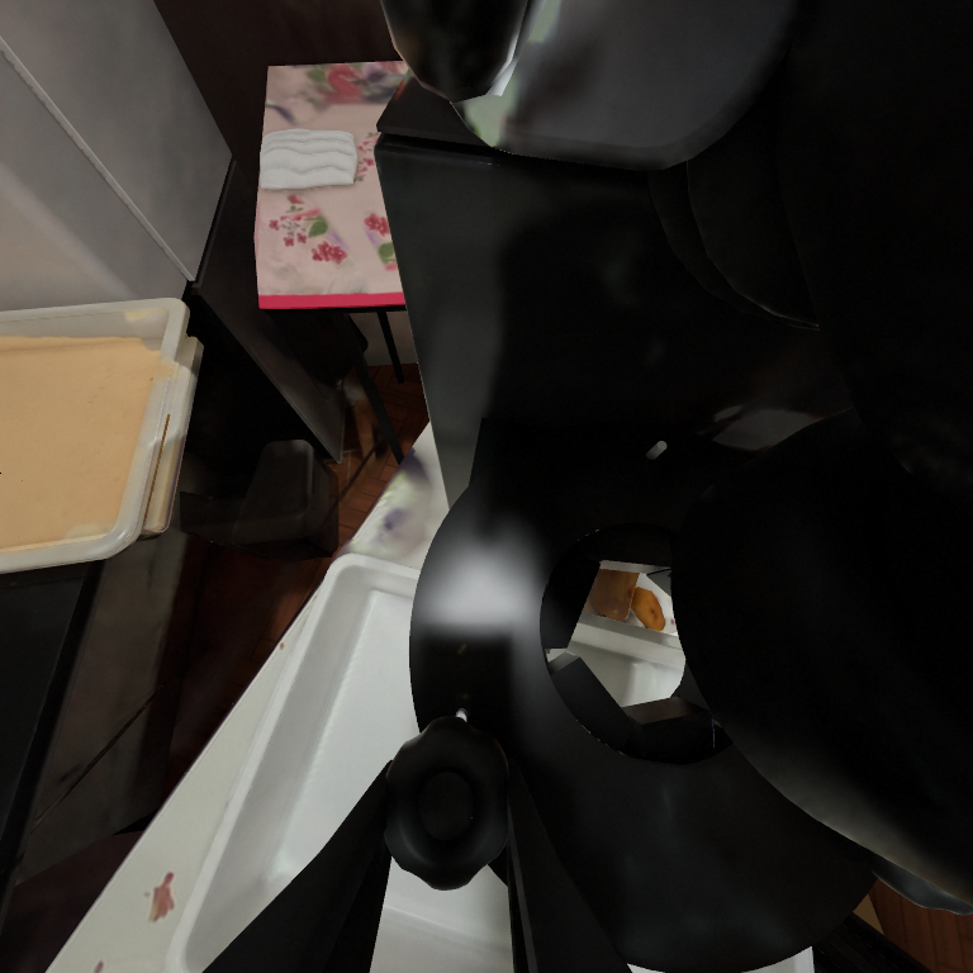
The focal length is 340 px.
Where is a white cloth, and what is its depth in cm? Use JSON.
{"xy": [286, 153], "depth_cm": 56.7}
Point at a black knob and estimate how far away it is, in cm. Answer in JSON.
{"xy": [463, 767], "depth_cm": 9.3}
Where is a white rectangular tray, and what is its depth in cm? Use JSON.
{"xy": [152, 490], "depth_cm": 39.5}
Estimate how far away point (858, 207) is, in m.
0.019
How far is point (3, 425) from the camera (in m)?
0.420
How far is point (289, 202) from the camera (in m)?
0.564
